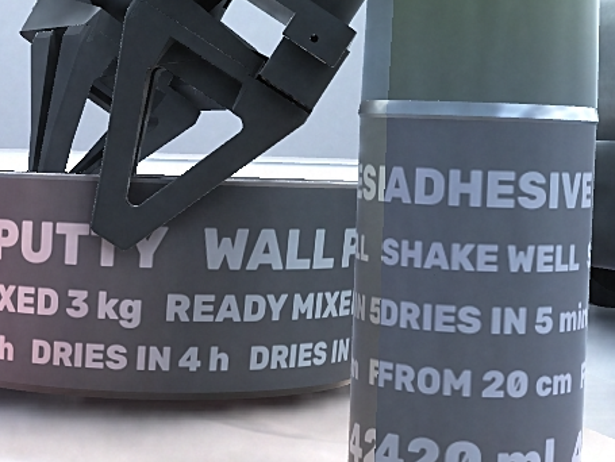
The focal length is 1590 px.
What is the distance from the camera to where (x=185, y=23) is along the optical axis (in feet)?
1.68

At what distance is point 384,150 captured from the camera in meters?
0.41

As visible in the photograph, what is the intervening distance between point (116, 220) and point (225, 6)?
0.323 feet

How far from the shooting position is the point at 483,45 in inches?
15.54

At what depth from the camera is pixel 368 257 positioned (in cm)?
41.6

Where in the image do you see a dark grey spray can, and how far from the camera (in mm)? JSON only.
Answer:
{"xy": [446, 393], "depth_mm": 401}

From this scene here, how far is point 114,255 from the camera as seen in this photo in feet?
1.78

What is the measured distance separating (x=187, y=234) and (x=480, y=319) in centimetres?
16.8

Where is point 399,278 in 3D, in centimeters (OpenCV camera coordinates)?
(2.3, 1.2, 40.6)

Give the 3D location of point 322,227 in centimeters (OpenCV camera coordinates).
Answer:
(0.5, -0.1, 56.7)

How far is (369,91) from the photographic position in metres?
0.42

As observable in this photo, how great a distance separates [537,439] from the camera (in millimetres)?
405

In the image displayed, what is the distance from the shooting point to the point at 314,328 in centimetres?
57.2

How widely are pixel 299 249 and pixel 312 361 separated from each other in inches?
1.68
